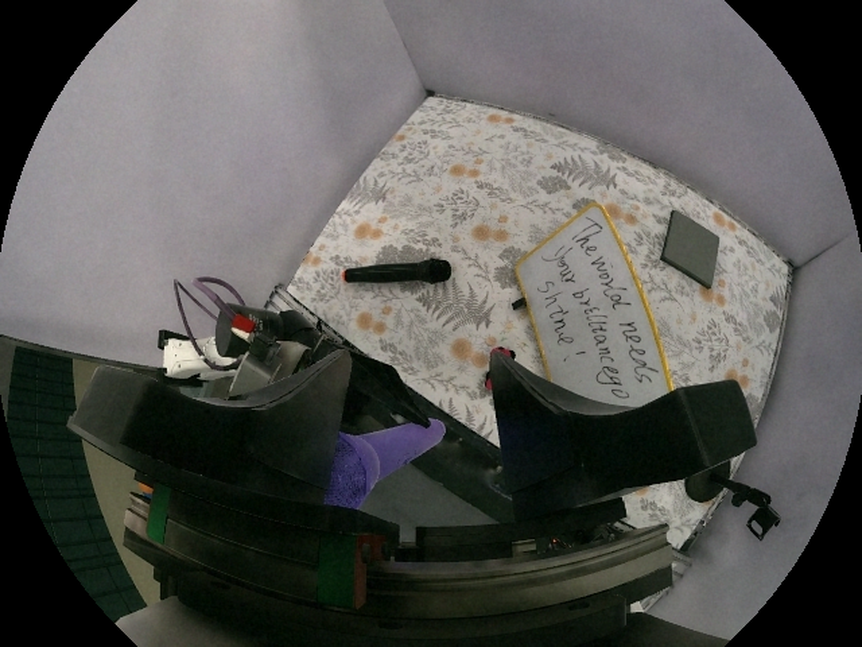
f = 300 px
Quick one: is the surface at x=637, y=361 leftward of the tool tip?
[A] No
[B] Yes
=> A
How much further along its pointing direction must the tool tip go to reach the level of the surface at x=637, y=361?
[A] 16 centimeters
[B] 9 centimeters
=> B
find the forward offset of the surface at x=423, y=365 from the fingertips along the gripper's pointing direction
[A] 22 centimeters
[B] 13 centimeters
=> A
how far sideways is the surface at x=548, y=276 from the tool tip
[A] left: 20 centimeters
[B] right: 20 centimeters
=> B
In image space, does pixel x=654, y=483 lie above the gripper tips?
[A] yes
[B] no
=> B
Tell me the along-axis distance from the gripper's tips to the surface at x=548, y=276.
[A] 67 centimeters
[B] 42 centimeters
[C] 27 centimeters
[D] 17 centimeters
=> C
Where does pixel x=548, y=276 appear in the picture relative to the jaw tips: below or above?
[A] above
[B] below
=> A
